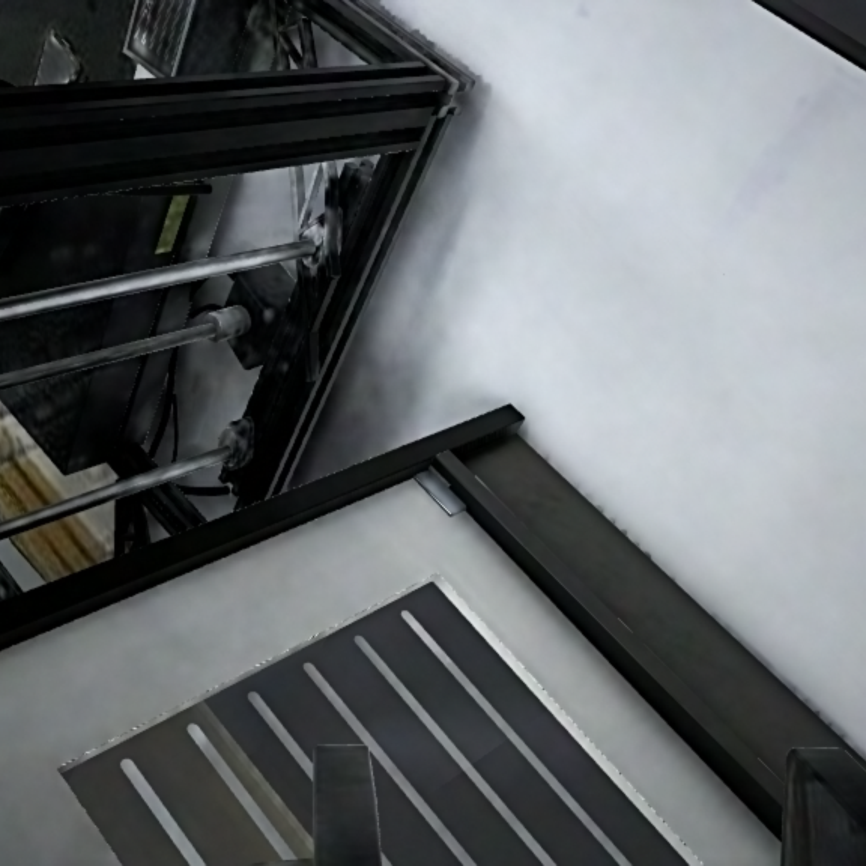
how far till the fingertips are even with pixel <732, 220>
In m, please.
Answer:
Roughly 0.409 metres ahead of the tips.
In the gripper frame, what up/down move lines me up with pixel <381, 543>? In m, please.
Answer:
The TCP, moving up or down in the end effector's frame to center on pixel <381, 543>, needs to go 0.062 metres down.
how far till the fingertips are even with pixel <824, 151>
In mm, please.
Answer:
378 millimetres from the fingertips.
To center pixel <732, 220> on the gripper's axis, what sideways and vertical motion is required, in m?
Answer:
Shift 0.151 metres to the right and 0.086 metres up.
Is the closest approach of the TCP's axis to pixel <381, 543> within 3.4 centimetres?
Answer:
no
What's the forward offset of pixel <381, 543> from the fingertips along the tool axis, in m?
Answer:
It's 0.388 metres.
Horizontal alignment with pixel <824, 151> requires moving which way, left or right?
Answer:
Right.
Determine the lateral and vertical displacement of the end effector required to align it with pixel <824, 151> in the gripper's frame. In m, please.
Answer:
To center pixel <824, 151> on the tool axis, the gripper moves 0.178 metres to the right and 0.114 metres up.
